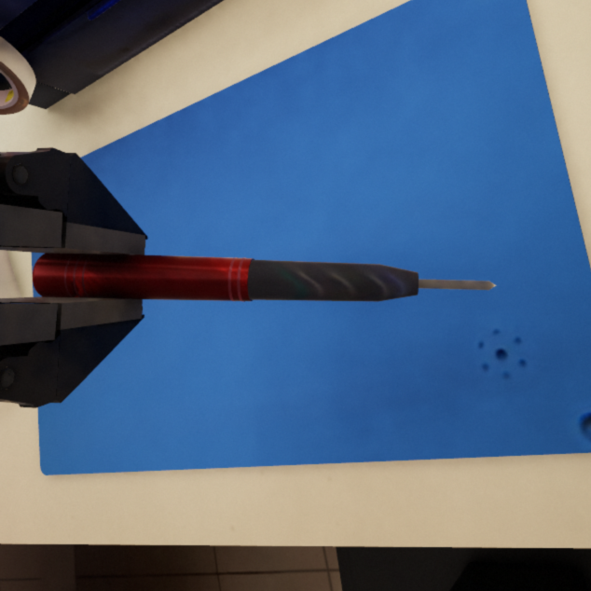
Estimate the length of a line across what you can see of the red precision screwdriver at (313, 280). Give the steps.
Physical size ≈ 12.8 cm
Endpoints: (32, 274), (495, 285)
Size in the image = √((495 − 32)² + (285 − 274)²) = 463 px
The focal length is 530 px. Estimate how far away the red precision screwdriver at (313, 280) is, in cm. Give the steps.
Depth = focal length × physical size ÷ size in the image = 530 × 12.8 ÷ 463 = 14.7 cm
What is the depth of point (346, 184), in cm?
23.8
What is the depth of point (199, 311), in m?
0.274
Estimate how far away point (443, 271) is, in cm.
21.2
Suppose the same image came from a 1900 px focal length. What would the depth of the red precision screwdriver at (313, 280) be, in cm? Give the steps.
Depth = focal length × physical size ÷ size in the image = 1900 × 12.8 ÷ 463 = 52.5 cm
